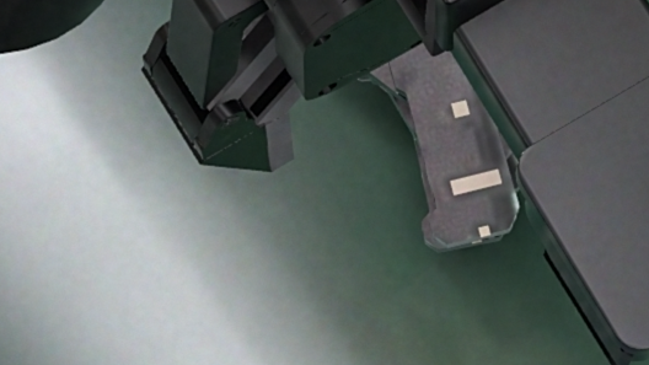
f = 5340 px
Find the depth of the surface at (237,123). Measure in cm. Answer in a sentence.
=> The range from the camera to the surface at (237,123) is 116.9 cm.
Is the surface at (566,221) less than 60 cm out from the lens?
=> no
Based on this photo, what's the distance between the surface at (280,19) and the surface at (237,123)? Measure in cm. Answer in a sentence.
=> A straight line from the surface at (280,19) to the surface at (237,123) would be 6.8 cm long.
